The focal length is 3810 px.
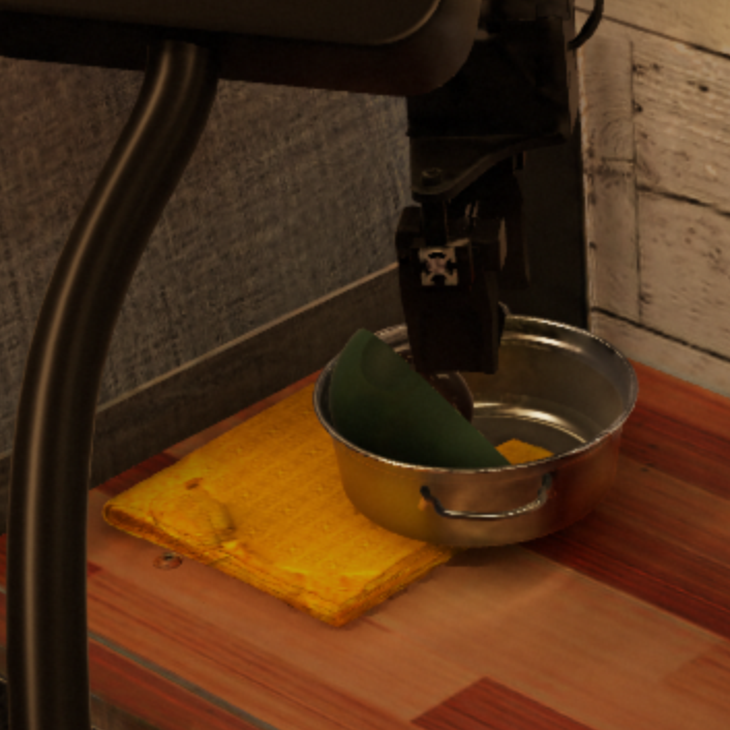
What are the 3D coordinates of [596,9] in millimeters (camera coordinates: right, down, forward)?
(64, -98, 1049)

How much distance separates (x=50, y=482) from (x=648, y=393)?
0.670 meters

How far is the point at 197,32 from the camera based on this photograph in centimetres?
59.9

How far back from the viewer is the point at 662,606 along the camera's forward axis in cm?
110.3

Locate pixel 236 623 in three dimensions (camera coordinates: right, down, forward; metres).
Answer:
(-0.037, 0.075, 1.112)

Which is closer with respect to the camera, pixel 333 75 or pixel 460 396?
pixel 333 75

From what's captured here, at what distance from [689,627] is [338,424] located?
0.127 m

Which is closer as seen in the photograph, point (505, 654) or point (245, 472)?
point (505, 654)

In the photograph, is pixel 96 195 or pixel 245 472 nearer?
pixel 96 195

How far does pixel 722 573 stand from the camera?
1116mm

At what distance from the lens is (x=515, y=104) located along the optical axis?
105.0 centimetres

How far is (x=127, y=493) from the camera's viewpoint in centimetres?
116.6

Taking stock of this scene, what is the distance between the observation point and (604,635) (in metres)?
1.091

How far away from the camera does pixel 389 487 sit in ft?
3.677

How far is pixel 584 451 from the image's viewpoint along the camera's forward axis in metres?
1.116

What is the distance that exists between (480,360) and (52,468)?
0.510m

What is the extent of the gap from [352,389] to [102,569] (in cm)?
9.3
